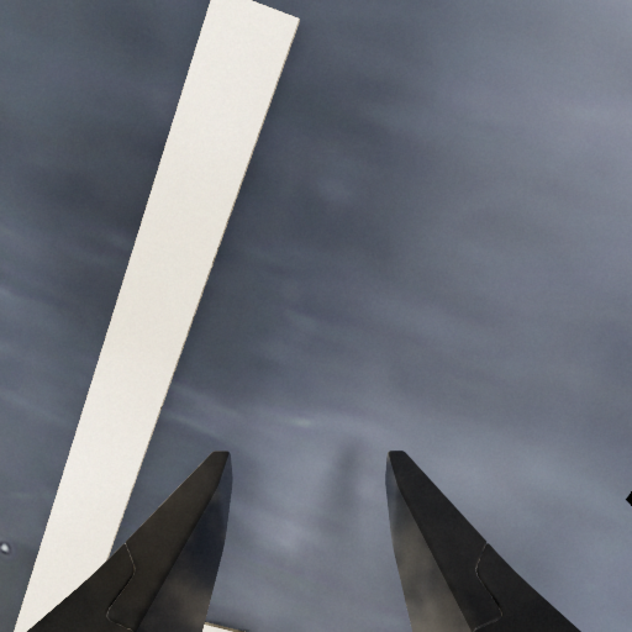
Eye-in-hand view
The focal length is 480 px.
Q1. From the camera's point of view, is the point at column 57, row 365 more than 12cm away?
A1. Yep

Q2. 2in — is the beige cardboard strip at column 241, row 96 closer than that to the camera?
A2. Nope

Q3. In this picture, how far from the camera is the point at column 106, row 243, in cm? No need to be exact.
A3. 16

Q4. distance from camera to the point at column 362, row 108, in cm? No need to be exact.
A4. 14

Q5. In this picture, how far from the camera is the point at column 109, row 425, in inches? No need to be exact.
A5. 7

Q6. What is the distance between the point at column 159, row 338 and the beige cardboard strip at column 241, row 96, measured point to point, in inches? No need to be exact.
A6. 3

